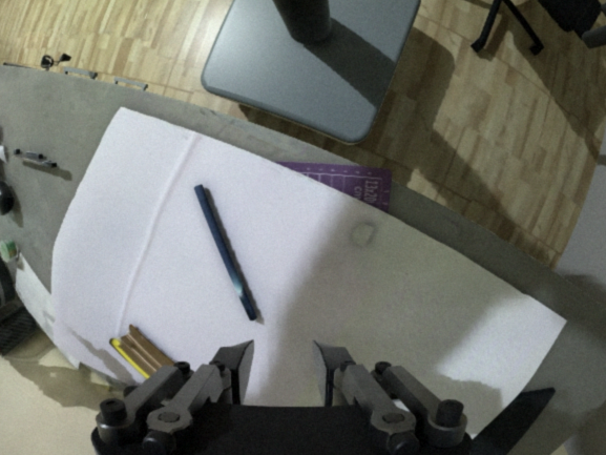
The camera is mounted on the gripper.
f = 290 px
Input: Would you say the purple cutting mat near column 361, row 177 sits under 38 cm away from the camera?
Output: yes
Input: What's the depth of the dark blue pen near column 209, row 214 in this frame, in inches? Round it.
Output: about 10 in
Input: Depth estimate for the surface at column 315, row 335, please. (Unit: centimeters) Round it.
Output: about 28 cm
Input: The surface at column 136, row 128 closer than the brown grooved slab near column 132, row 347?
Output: yes
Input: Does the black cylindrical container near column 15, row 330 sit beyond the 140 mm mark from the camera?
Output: yes
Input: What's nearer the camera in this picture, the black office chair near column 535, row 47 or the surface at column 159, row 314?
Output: the surface at column 159, row 314
